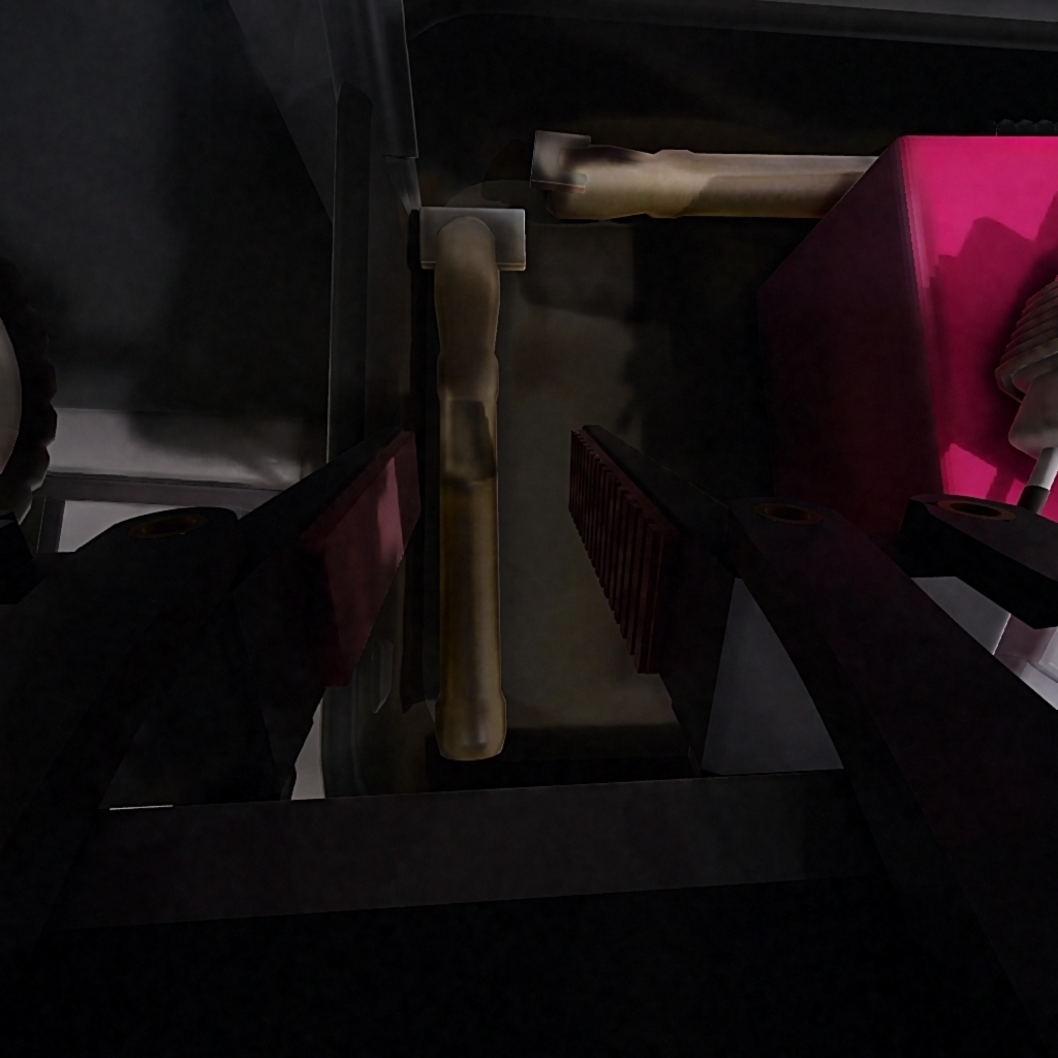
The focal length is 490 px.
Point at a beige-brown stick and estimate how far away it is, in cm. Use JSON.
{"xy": [470, 429], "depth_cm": 15.9}
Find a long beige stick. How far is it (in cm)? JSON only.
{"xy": [717, 192], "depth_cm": 17.7}
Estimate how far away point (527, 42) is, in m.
0.155
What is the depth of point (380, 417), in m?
0.150
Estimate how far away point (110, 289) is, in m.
0.414
